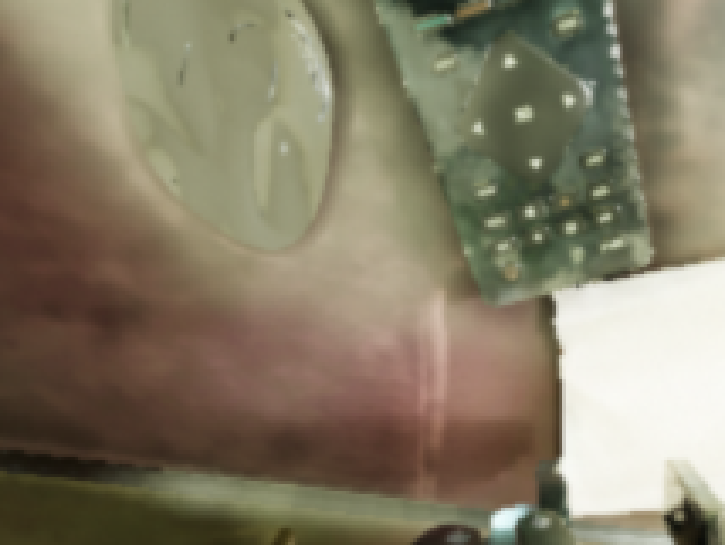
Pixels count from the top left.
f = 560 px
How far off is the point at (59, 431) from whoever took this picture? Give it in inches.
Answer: roughly 10.2 inches
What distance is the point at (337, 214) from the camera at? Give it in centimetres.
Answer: roughly 20.3 centimetres
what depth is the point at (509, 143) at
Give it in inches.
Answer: roughly 6.3 inches
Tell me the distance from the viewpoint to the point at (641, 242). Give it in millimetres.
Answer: roughly 158 millimetres
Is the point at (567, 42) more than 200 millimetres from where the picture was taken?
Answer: no
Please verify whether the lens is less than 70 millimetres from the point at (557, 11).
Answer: no
